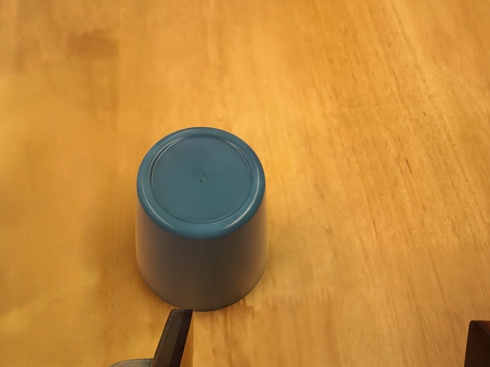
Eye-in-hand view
In its own frame, the gripper should go toward pixel <476, 197> by 12.4cm right and 1.5cm up.
Distance from the claw tips to pixel <433, 0> is estimated at 33.8cm.
For a straight-on approach to pixel <60, 129>, shift the end effector 14.8cm left and 5.8cm up.
Looking down the gripper's axis, the fingertips are behind pixel <60, 129> by 16.4cm.
